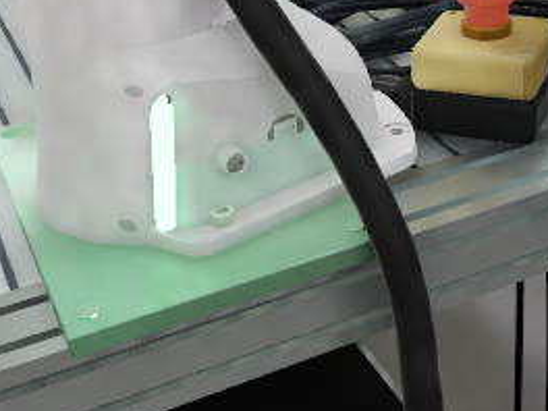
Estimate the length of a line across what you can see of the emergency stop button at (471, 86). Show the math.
Actual size ≈ 9.7 cm
Opposite edges: (434, 133), (529, 16)
Size in pixels = √((529 − 434)² + (133 − 16)²) = 151 px
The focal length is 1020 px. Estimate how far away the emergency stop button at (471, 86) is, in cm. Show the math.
Distance = focal length × actual size / size in pixels = 1020 × 9.7 / 151 = 65.5 cm
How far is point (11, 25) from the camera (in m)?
0.86
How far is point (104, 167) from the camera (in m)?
0.53
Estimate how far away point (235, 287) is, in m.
0.51
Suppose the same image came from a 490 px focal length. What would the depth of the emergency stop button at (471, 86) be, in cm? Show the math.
Distance = focal length × actual size / size in pixels = 490 × 9.7 / 151 = 31.5 cm
